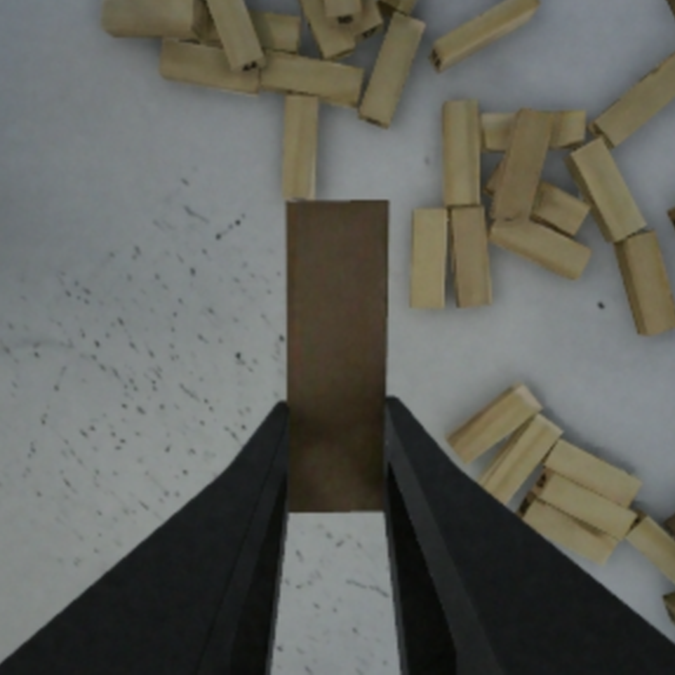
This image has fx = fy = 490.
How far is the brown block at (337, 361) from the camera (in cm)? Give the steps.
Physical size ≈ 7.0 cm
Endpoints: (337, 199), (337, 512)
Apparent size = 512 - 199 = 313 px
Depth = focal length · physical size / apparent size = 490 · 7.0 / 313 = 11.0 cm
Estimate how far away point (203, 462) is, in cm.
27.3
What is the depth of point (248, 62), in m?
0.233
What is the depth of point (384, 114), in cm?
24.2
